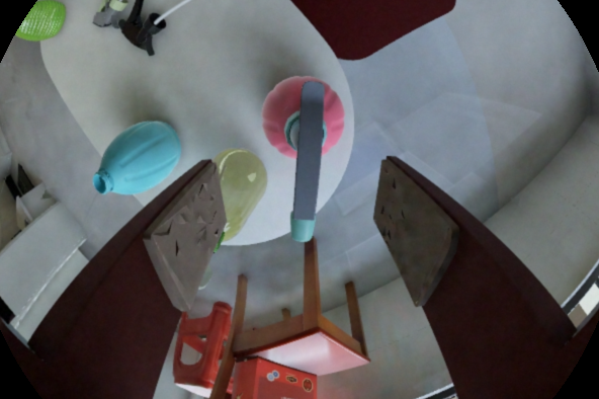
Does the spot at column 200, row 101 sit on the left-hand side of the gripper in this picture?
Yes

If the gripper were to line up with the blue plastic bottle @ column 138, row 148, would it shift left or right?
Left.

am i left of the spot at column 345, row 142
Yes

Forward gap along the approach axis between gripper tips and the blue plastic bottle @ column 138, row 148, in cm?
Roughly 15cm.

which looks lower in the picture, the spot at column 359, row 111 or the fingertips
The fingertips are lower in the picture.

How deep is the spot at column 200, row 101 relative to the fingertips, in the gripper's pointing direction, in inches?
It's 9in.

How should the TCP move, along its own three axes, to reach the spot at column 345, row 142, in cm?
Measured from the fingertips in the gripper's own frame, the spot at column 345, row 142 lies 7cm to the right, 4cm down and 23cm forward.

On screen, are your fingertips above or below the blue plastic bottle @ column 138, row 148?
In the photo, the fingertips are below the blue plastic bottle @ column 138, row 148.

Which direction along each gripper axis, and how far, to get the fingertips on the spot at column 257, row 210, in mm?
Move the gripper 62mm to the left, 146mm down and 236mm forward.

